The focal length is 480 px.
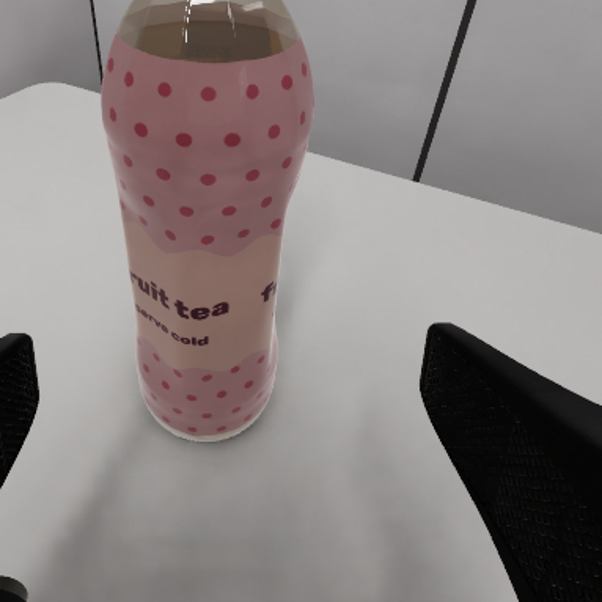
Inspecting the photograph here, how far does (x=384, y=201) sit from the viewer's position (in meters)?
0.380

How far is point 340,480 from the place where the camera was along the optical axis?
0.764ft

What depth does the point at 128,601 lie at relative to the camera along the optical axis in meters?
0.191

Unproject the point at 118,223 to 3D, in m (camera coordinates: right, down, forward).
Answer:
(-0.132, -0.057, 0.321)

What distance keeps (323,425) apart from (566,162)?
0.341m

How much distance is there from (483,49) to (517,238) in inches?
6.39

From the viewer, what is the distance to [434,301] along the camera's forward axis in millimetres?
314

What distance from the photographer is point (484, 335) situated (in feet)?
0.988

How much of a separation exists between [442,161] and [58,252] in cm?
35.8

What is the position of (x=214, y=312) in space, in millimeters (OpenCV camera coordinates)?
(-31, 2, 166)

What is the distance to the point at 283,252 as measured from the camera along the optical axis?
325mm

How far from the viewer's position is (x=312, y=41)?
0.425m

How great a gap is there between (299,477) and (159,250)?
0.128 m

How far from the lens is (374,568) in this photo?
0.214m
